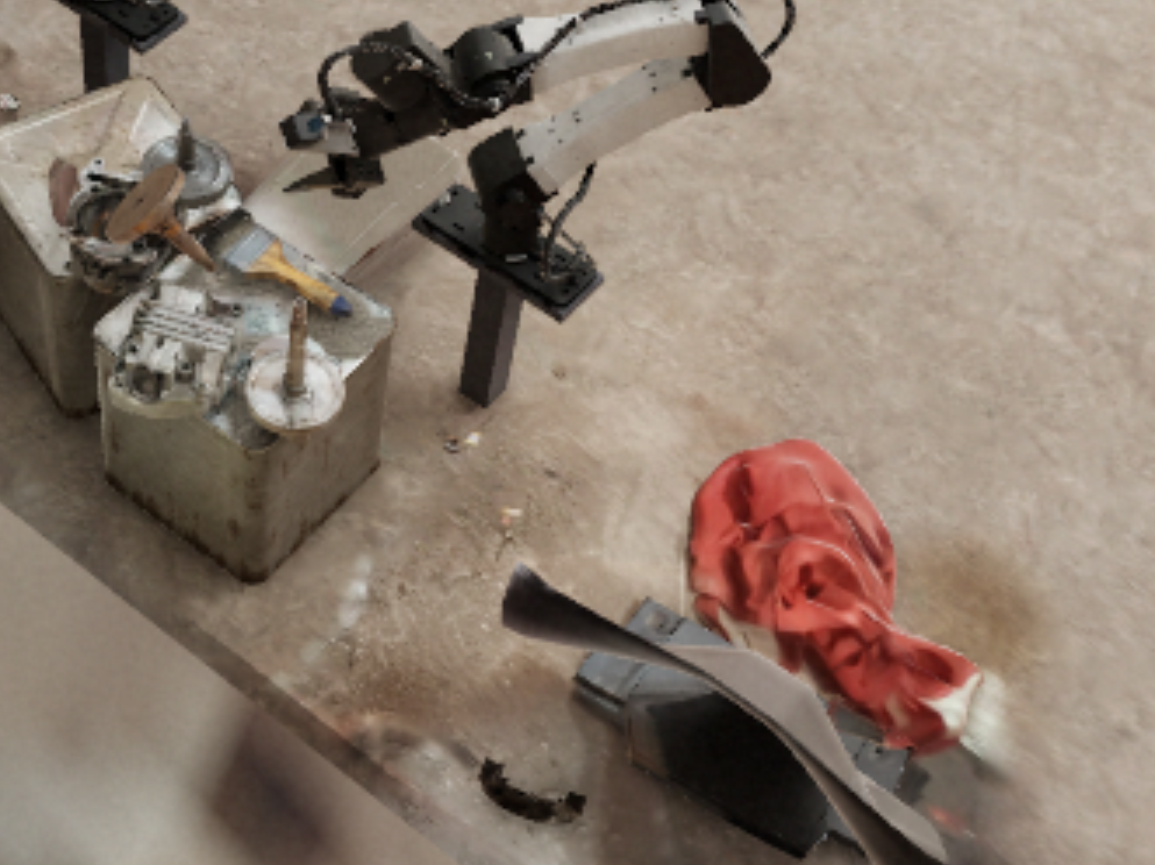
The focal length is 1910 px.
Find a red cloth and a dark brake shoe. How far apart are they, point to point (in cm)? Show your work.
Red cloth: at (811, 584), depth ≈ 210.5 cm
Dark brake shoe: at (521, 800), depth ≈ 197.3 cm
Offset in the image plane ≈ 39.2 cm
Depth offset = 210.5 − 197.3 = 13.2 cm
Straight-line distance = √(offset in the image plane² + depth offset²) = √(39.2² + 13.2²) = 41.4 cm
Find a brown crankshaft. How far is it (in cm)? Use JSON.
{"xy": [130, 214], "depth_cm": 195.3}
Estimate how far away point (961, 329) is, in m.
2.42
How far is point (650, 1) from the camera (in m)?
1.87
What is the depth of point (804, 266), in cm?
247.4
